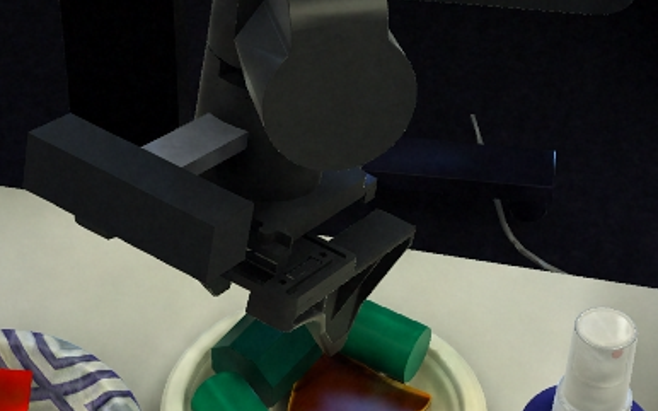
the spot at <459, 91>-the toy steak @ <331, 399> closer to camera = toy steak @ <331, 399>
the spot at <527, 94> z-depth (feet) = 7.5
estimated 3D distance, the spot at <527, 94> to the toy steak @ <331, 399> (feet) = 5.1
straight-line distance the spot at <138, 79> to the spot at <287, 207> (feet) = 1.1
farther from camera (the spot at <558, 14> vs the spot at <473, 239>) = spot at <558, 14>
